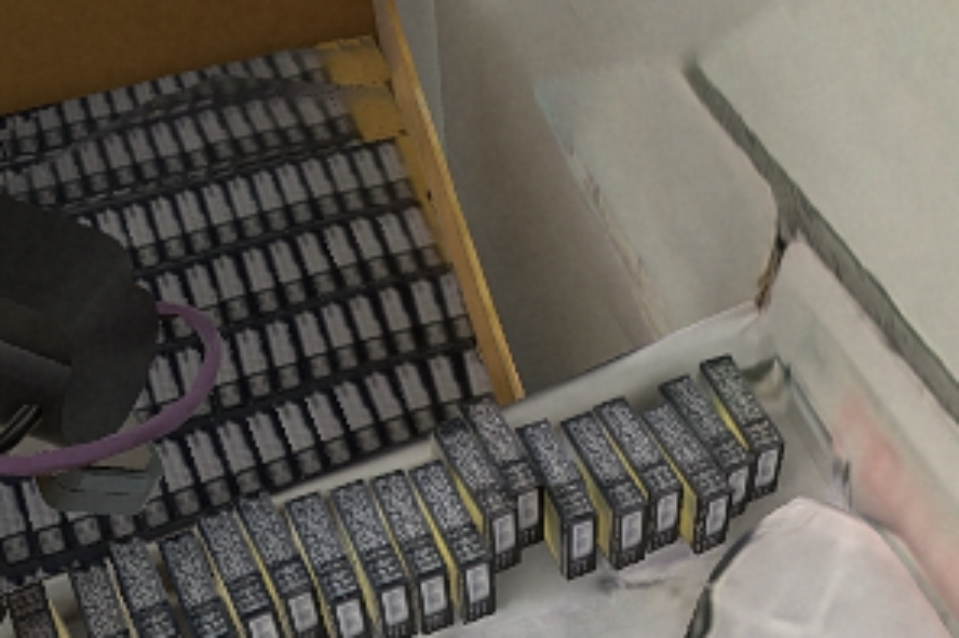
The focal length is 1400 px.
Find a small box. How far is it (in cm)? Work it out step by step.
Position in the image: (643, 467)
Opposite edges: (618, 398), (673, 541)
Span in the image = √((673 − 618)² + (541 − 398)²) = 153 px
Real span ≈ 7.9 cm
Depth = focal length × real span / span in the image = 1400 × 7.9 / 153 = 72.3 cm
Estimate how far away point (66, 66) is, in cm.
113.1
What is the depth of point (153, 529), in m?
0.84
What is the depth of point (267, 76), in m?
1.17
